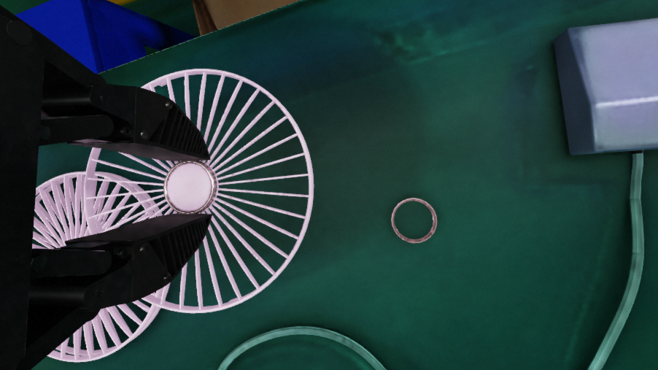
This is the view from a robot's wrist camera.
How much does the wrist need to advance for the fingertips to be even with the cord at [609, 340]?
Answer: about 0.048 m
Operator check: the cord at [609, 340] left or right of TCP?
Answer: right
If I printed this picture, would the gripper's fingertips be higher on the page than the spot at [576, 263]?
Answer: yes
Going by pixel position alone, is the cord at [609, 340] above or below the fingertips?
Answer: below
